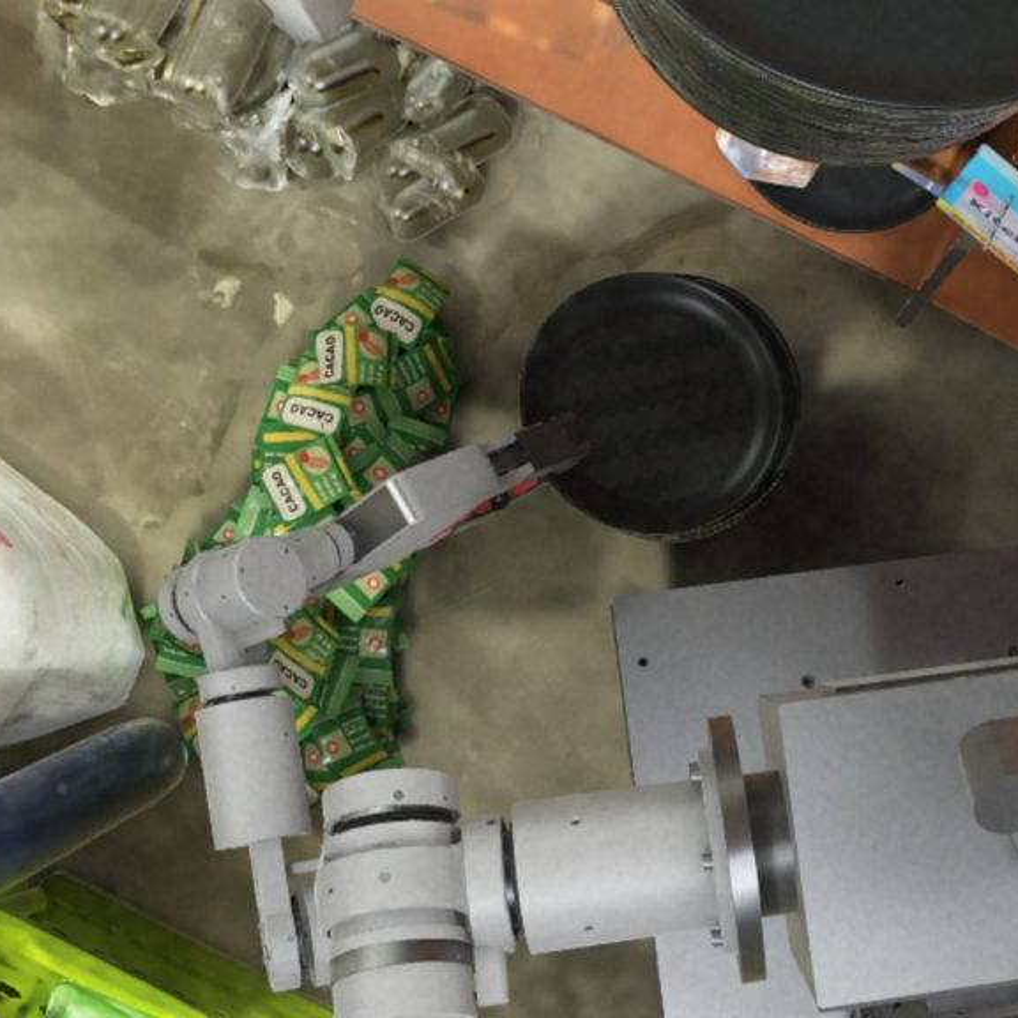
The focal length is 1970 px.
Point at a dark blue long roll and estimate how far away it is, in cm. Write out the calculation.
Pixel: (30, 805)
Edge pixels: (2, 777), (49, 864)
Apparent size = sqrt((49 - 2)^2 + (864 - 777)^2) = 99 px
True size ≈ 8.9 cm
Depth = focal length * true size / apparent size = 1970 * 8.9 / 99 = 177.1 cm
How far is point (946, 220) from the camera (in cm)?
199.3
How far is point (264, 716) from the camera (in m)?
1.49
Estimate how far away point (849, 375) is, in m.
2.19
